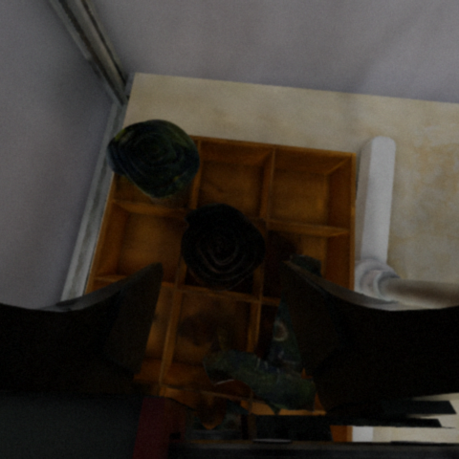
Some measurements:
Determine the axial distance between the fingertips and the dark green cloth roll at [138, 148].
0.112 m
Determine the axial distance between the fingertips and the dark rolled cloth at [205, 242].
0.036 m
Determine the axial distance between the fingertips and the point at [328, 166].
0.144 m
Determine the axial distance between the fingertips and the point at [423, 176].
0.154 m
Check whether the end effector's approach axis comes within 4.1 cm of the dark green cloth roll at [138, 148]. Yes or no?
no
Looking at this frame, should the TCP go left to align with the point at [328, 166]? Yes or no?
no
